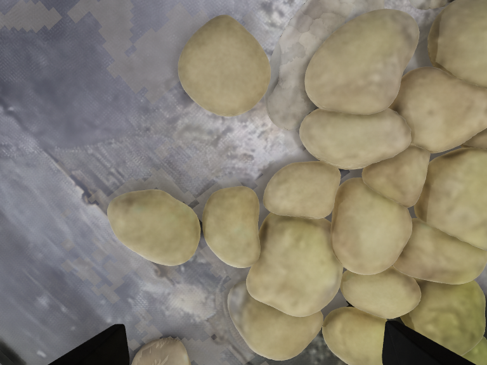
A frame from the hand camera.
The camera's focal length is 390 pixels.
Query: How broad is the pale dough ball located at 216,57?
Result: About 0.064 m
